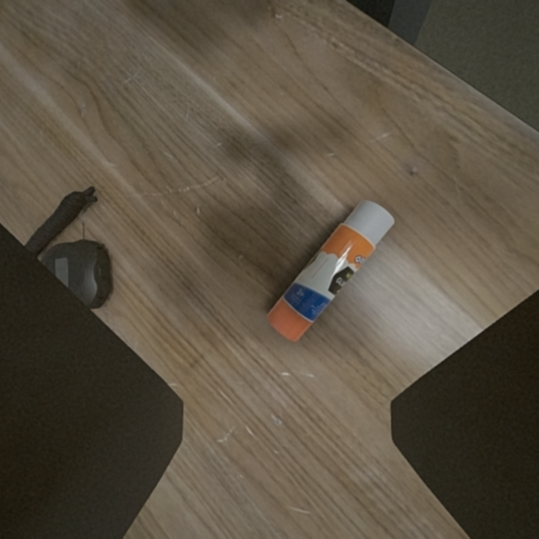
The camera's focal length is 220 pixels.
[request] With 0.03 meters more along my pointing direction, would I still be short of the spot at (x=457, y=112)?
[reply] yes
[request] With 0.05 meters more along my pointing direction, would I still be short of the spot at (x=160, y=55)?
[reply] yes
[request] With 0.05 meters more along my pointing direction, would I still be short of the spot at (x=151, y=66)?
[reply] yes
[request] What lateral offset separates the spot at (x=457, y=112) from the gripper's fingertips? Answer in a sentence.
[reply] Lining my fingers up with the spot at (x=457, y=112) takes a sideways move of 0.116 meters right.
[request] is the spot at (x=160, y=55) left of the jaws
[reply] yes
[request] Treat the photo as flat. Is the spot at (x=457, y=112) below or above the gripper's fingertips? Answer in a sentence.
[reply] The spot at (x=457, y=112) appears above the gripper's fingertips in the photo.
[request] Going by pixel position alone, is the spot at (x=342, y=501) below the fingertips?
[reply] Yes.
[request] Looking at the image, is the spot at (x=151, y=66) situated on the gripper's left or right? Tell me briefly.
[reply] Measured against the claw, the spot at (x=151, y=66) lies left.
